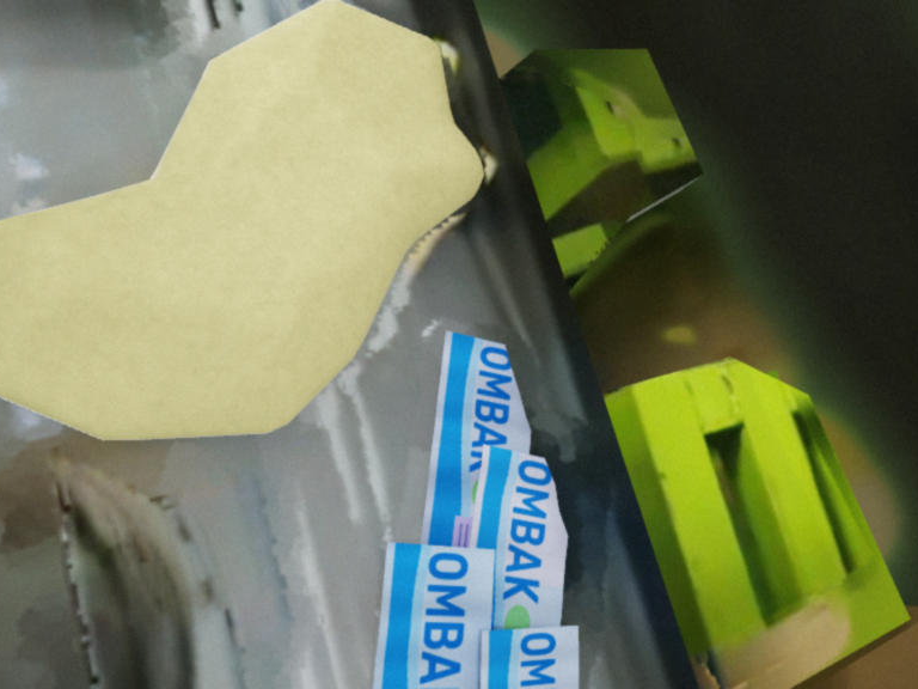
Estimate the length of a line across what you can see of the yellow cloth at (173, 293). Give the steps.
Real size ≈ 14.1 cm
Edges: (16, 404), (449, 102)
Size in pixels = √((449 − 16)² + (404 − 102)²) = 528 px
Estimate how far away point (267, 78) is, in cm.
19.3
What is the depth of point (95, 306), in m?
0.163
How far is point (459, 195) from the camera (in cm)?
21.6
